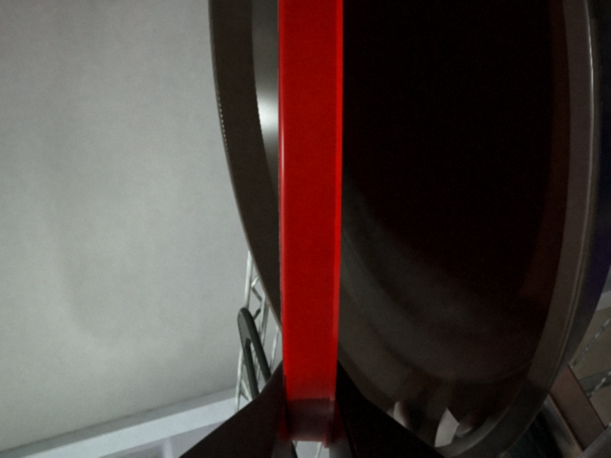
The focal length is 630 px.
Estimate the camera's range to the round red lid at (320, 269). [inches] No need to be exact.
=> I'd estimate 5 inches.
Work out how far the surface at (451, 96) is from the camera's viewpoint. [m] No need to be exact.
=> Roughly 0.21 meters from the viewpoint.
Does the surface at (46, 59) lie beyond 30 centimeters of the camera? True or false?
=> true
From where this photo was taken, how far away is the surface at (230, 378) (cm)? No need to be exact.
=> Roughly 99 centimeters from the viewpoint.
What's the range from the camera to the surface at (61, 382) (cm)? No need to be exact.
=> Looks like 86 centimeters.
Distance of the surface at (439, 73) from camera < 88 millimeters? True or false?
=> false
